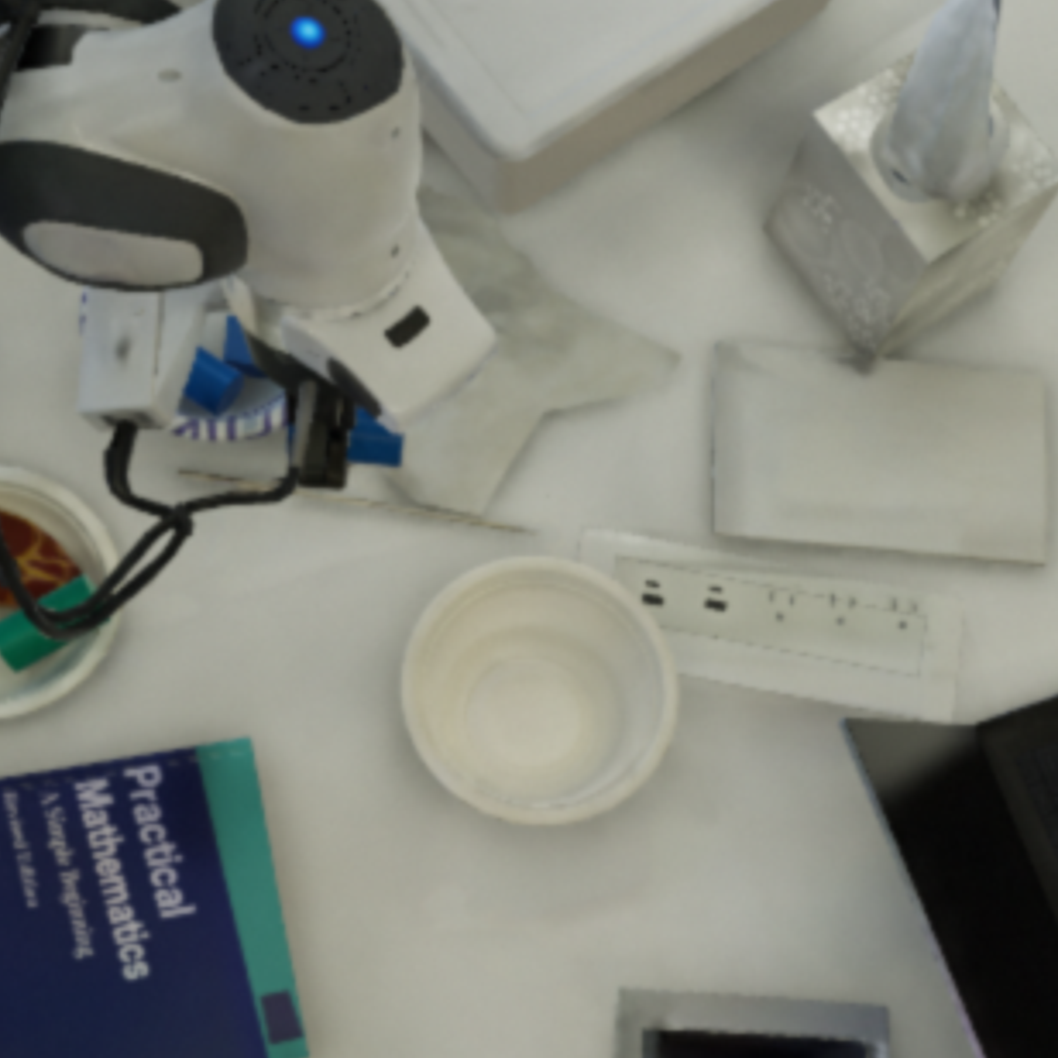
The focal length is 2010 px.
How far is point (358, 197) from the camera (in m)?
0.779
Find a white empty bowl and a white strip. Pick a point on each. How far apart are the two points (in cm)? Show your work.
White empty bowl: pixel (492, 702), depth ≈ 116.3 cm
White strip: pixel (836, 620), depth ≈ 121.4 cm
Gap in the image plane ≈ 21.0 cm
Depth gap = 121.4 - 116.3 = 5.1 cm
Straight-line distance = √(gap in the image plane² + depth gap²) = √(21.0² + 5.1²) = 21.6 cm
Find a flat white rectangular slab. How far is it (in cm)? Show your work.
Location: (795, 424)
Edges: (711, 438), (1046, 468)
Span in pixels = √((1046 - 711)² + (468 - 438)²) = 336 px
Real span ≈ 21.2 cm
Distance from the camera = focal length × real span / span in pixels = 2010 × 21.2 / 336 = 126.8 cm
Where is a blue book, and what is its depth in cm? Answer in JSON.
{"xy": [121, 929], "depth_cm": 106.3}
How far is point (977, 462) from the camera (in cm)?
124.6
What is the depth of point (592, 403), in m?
1.222
